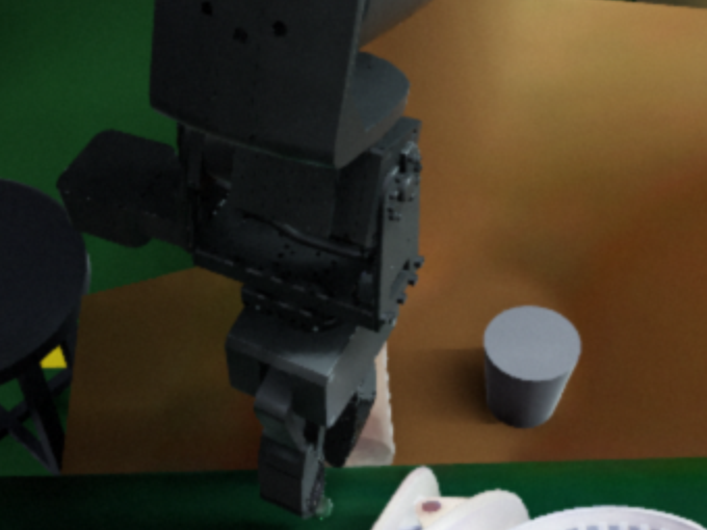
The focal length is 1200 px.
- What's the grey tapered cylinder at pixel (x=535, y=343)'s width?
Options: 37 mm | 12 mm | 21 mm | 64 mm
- 64 mm
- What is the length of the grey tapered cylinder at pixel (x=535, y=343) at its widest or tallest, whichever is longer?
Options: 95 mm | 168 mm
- 95 mm
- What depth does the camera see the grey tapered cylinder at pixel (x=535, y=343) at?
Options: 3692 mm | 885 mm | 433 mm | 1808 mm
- 885 mm
